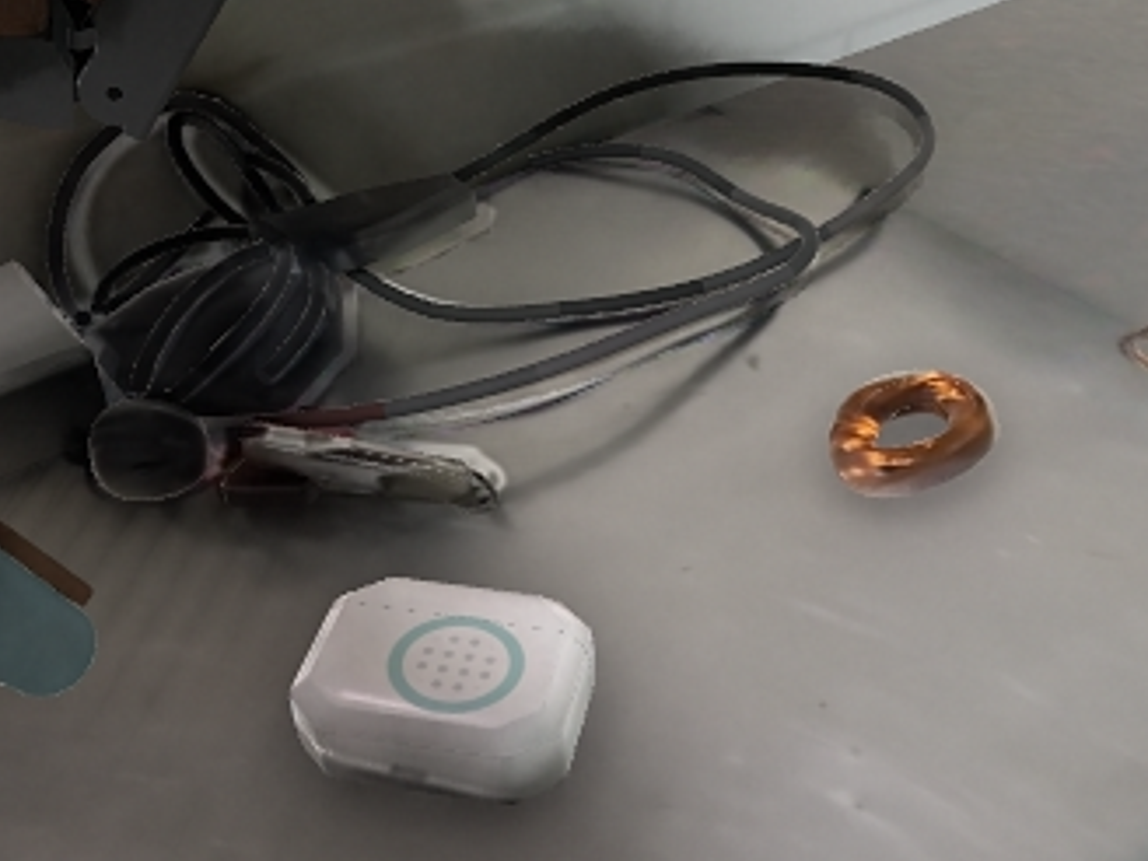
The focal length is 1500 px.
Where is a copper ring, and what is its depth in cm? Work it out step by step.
Location: (978, 414)
Opposite edges: (829, 434), (996, 434)
Size in the image = 996 - 829 = 167 px
Physical size ≈ 3.9 cm
Depth = focal length × physical size / size in the image = 1500 × 3.9 / 167 = 35.0 cm
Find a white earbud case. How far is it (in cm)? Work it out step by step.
Location: (498, 691)
Opposite edges: (301, 666), (587, 710)
Size in the image = √((587 - 301)² + (710 - 666)²) = 289 px
Physical size ≈ 5.5 cm
Depth = focal length × physical size / size in the image = 1500 × 5.5 / 289 = 28.5 cm
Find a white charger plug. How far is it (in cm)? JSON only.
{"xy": [26, 376], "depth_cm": 35.0}
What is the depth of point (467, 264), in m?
0.431
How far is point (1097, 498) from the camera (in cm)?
34.7
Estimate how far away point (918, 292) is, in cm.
41.4
